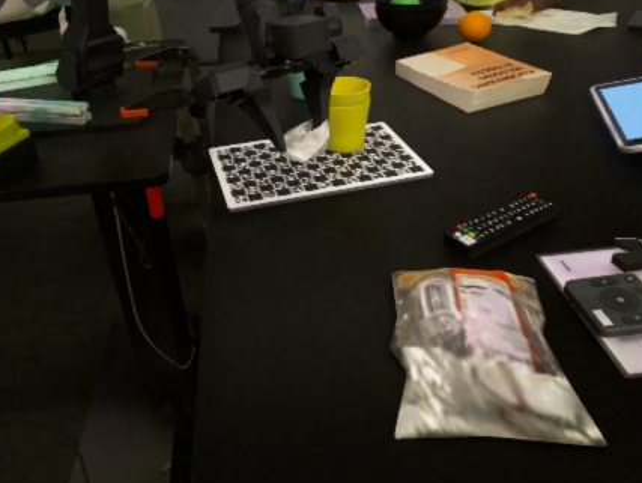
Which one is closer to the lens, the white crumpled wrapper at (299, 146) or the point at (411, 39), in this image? white crumpled wrapper at (299, 146)
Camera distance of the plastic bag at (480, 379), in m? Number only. 0.553
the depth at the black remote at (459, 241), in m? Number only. 0.718
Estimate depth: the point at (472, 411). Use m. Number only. 0.529
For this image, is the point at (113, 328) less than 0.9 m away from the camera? No
